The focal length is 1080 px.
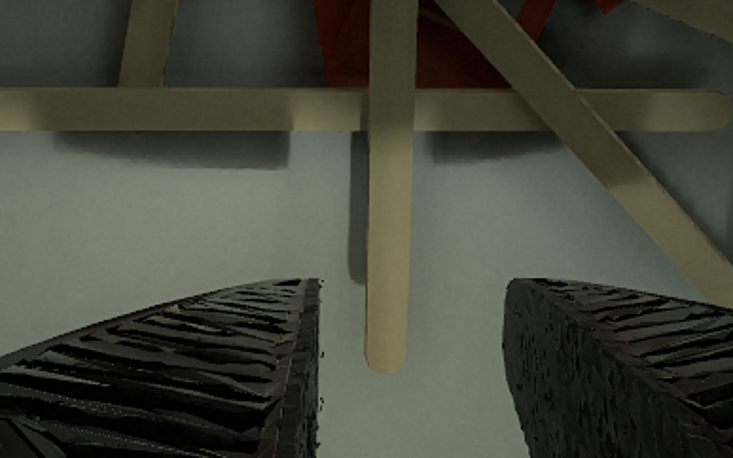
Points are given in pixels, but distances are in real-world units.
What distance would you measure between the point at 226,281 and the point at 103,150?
0.091 ft

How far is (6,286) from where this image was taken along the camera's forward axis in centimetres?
16.4

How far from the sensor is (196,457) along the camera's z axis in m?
0.068

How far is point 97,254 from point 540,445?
0.271 feet

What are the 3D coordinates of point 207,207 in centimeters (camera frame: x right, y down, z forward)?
(-2.4, -0.3, 16.3)

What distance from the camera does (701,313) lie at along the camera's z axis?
0.100m

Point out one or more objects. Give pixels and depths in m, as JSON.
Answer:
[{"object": "stirrer", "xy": [385, 192], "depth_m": 0.144}]

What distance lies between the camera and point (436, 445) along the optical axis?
0.185 meters

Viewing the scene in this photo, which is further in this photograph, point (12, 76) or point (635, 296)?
point (12, 76)

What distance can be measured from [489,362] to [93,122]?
0.076 m

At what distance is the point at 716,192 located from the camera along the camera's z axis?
171mm

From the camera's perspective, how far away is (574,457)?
0.096 meters

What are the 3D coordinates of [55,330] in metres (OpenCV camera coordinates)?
(-0.049, 0.016, 0.168)

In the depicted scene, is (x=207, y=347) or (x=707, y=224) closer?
(x=207, y=347)

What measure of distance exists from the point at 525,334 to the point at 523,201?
0.057m

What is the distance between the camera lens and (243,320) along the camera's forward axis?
0.095 metres

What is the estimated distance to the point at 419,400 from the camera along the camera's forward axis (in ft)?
0.593

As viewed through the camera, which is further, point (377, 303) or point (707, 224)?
point (707, 224)
